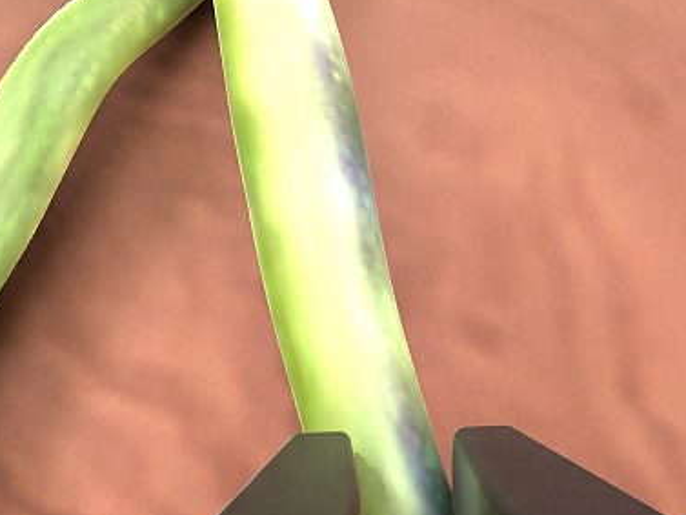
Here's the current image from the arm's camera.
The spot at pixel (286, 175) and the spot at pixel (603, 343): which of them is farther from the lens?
the spot at pixel (603, 343)
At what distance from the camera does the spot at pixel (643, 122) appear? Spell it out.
sixteen centimetres
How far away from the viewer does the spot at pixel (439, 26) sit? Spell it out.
seventeen centimetres
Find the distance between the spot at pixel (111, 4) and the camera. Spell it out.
sixteen centimetres
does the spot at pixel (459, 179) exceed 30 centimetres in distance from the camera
no
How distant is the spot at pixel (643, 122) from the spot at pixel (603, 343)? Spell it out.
three centimetres
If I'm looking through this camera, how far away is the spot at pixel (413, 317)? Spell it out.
fifteen centimetres
